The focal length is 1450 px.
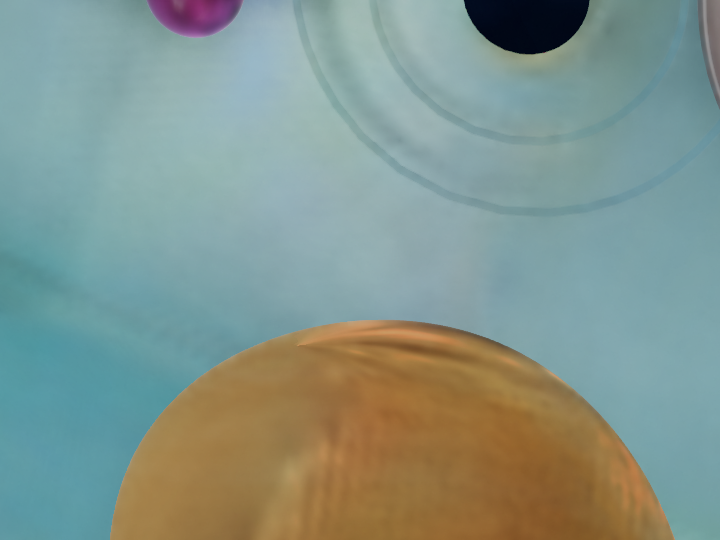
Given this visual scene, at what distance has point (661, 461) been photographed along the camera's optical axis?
0.235 m

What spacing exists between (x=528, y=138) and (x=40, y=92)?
7.5 centimetres

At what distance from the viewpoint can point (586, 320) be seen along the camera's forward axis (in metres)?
0.225

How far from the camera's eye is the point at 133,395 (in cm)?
22.6

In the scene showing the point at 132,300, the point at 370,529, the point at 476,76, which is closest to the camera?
the point at 370,529

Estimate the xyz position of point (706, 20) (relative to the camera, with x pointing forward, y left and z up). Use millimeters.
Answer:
(145, -34, 25)

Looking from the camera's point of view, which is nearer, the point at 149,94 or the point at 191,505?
the point at 191,505

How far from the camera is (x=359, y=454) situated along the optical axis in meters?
0.119

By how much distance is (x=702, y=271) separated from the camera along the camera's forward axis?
218mm

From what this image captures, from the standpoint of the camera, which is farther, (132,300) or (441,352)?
(132,300)

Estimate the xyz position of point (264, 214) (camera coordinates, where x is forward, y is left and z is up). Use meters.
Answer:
(0.227, 0.015, 0.009)

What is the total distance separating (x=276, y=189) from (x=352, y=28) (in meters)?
0.029

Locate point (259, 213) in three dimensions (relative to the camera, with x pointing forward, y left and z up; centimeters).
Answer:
(22.7, 1.6, 0.9)

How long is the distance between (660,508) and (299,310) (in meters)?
0.107

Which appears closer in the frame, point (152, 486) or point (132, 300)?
point (152, 486)

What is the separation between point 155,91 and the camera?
22.0 centimetres

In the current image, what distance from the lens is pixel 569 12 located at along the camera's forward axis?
8.87 inches

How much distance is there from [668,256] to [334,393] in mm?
109

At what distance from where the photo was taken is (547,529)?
122 mm

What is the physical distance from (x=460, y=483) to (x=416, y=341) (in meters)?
0.014

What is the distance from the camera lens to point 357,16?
0.690 ft

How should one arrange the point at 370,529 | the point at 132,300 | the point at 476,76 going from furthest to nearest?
the point at 132,300, the point at 476,76, the point at 370,529

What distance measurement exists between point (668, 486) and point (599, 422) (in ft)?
0.368
